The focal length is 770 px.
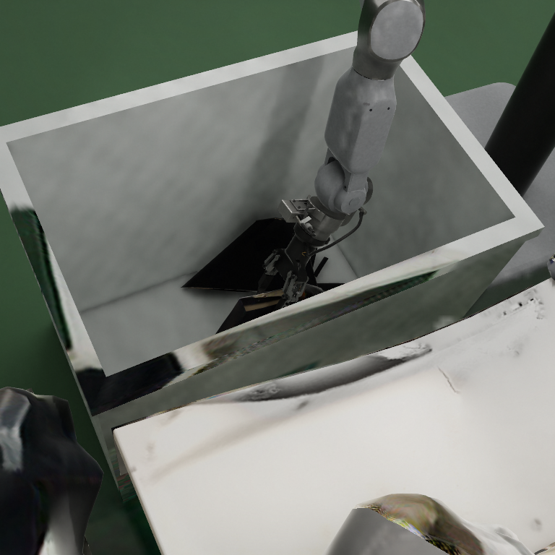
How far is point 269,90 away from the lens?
4.673 feet

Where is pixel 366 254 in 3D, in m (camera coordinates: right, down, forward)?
(0.209, -0.054, 1.808)

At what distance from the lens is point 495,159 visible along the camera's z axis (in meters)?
1.66

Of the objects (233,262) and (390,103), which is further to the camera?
(233,262)

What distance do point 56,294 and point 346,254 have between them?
0.95 metres

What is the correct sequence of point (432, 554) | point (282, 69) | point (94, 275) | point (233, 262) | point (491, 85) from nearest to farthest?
point (432, 554) < point (282, 69) < point (94, 275) < point (233, 262) < point (491, 85)

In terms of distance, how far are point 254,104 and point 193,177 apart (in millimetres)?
202

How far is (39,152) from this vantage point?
1.28 meters

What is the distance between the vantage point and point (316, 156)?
5.517 ft

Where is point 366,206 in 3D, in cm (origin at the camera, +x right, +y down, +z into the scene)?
(20.1, -16.0, 172.4)

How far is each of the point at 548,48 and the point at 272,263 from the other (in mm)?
649

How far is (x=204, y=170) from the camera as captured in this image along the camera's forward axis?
1.53 meters

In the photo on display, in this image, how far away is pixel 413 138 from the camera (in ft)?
4.79

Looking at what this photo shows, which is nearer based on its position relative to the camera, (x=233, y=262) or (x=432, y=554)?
(x=432, y=554)

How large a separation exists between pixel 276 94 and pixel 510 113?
492 millimetres

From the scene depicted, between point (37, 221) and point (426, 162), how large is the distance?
71.9 cm

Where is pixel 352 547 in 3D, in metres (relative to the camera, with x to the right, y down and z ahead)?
(0.069, 0.247, 0.702)

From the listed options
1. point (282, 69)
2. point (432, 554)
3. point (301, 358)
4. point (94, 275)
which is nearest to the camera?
point (432, 554)

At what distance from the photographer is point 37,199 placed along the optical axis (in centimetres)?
137.2

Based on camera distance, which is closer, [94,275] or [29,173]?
[29,173]

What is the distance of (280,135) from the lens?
1.56m

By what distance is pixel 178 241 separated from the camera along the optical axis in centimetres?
170.7

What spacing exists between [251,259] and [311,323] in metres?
0.67
